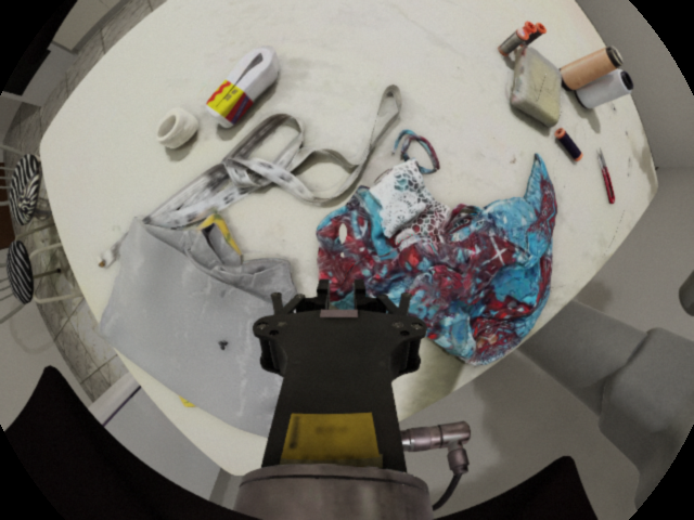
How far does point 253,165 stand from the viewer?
0.870ft

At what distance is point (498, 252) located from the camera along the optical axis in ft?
0.939

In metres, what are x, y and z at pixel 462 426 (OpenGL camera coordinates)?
(0.043, -0.062, -0.078)

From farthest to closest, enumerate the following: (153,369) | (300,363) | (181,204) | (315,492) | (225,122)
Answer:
(153,369) > (181,204) > (225,122) > (300,363) > (315,492)

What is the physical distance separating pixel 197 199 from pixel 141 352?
24.9 cm

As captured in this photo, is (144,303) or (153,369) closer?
(144,303)

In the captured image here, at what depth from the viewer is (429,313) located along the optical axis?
29.6 cm

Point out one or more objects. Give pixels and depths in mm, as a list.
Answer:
- pincushion (530,83): 237 mm
- white elastic pack (235,89): 224 mm
- measuring tape (196,198): 277 mm
- small white tape roll (178,128): 230 mm
- peach thread cone (577,78): 230 mm

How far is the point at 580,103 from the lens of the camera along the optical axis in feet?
0.894

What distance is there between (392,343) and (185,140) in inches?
12.70

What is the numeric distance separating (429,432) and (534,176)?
355mm

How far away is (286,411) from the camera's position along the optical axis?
0.079 m

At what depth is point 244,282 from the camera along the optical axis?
0.904 ft

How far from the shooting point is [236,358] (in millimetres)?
302

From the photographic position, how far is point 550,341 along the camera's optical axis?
1.259 ft

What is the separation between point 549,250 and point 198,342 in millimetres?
499

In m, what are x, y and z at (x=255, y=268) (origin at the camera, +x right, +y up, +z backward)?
(-0.100, -0.009, -0.276)

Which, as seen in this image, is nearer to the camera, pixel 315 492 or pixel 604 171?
pixel 315 492
